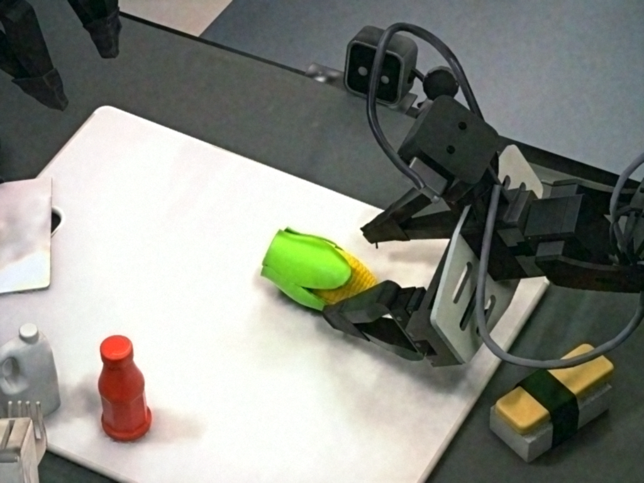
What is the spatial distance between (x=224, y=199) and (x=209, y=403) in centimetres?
17.9

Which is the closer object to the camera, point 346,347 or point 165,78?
point 346,347

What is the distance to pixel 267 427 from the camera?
1383 millimetres

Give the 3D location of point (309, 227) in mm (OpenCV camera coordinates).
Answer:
(-8, -10, 1500)

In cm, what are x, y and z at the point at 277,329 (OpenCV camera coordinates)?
(-2.9, 5.7, 143.8)

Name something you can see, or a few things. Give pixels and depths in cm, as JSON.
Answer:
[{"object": "omelette sushi", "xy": [565, 399], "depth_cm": 135.8}, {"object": "red bottle", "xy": [121, 401], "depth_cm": 134.8}, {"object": "green husk leaf", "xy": [303, 270], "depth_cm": 141.9}]

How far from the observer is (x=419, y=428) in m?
1.38

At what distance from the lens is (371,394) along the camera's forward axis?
1.40 m

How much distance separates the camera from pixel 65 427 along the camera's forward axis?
1.39 metres

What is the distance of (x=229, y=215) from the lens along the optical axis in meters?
1.51

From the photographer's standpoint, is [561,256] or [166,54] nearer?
[561,256]

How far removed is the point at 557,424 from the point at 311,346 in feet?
0.56

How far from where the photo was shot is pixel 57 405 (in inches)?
54.81

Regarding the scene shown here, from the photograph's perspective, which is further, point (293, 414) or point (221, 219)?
point (221, 219)

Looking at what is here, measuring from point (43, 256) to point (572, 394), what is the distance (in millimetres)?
372

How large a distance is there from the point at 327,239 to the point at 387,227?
40mm

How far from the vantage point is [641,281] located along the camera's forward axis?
4.229 ft

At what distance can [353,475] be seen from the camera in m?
1.36
